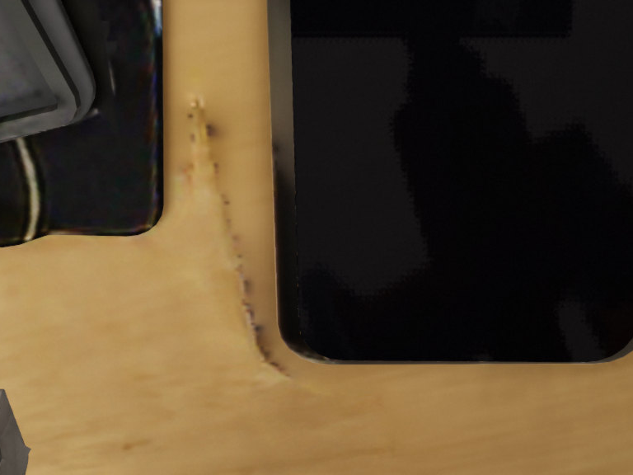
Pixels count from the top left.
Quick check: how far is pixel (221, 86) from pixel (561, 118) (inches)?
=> I'd say 2.5 in.
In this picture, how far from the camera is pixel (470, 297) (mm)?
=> Somewhere near 205 mm.
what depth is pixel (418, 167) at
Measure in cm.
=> Close to 18.9 cm.
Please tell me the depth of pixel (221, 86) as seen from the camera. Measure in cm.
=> Around 19.2 cm.
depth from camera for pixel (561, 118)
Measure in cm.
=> Its depth is about 18.4 cm.
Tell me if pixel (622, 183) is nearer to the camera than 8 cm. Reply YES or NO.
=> NO
